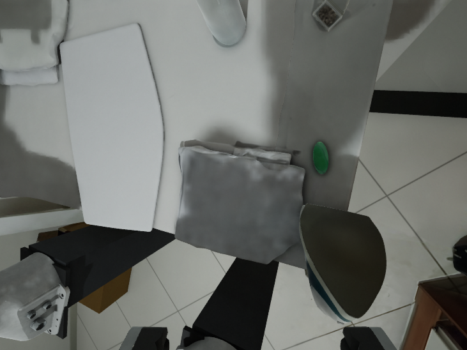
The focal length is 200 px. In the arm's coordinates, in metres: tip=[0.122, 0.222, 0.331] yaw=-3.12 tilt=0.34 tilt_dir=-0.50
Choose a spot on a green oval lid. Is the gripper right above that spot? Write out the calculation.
Green oval lid: pixel (320, 156)
Where the gripper would land: (290, 199)
Offset right in the picture ≈ 0.053 m
Offset up in the picture ≈ 0.083 m
Picture right, in the arm's axes = (cos(yaw), sin(yaw)) = (cos(-3.12), sin(-3.12)) = (-1.000, -0.022)
Picture up, in the arm's axes = (-sin(yaw), cos(yaw)) = (0.022, -1.000)
Move = offset right * picture right + offset up * picture up = 0.053 * (-1.000, -0.022) + 0.083 * (0.022, -1.000) = (-0.051, -0.084) m
New position = tip + move = (0.122, 0.222) + (-0.051, -0.084) = (0.071, 0.138) m
Length of the move = sqrt((-0.051)^2 + (-0.084)^2) = 0.098 m
Lined up (within 0.02 m)? 0.098 >= 0.02, so no
